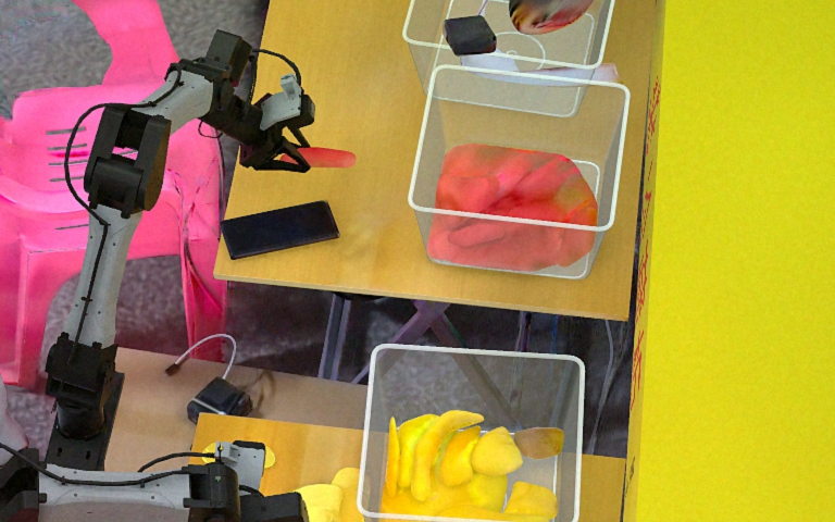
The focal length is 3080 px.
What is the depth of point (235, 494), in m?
3.679
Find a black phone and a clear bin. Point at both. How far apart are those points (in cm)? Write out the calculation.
Black phone: pixel (302, 220), depth ≈ 449.6 cm
Clear bin: pixel (601, 116), depth ≈ 454.9 cm
Difference across the image ≈ 46.6 cm
Depth difference = 454.9 − 449.6 = 5.3 cm
Straight-line distance = √(difference across the image² + depth difference²) = √(46.6² + 5.3²) = 46.9 cm
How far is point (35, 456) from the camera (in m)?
3.652
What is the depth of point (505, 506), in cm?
421.8
